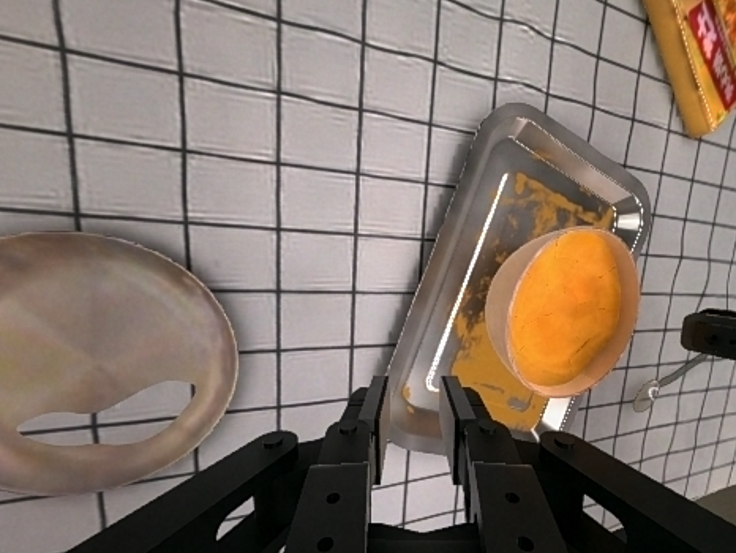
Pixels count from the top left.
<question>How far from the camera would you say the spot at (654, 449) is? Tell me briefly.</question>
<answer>About 30.1 centimeters.</answer>
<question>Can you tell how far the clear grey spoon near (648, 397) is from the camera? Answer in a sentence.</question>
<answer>I'd say 28.4 centimeters.</answer>
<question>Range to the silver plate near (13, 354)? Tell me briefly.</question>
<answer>About 18.3 centimeters from the camera.</answer>
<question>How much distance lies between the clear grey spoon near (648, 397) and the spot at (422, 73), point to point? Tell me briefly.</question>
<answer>About 37.6 centimeters apart.</answer>
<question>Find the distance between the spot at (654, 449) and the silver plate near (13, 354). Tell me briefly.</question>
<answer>Around 54.4 centimeters.</answer>
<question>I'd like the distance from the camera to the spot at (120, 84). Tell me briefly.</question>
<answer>Somewhere near 18.4 centimeters.</answer>
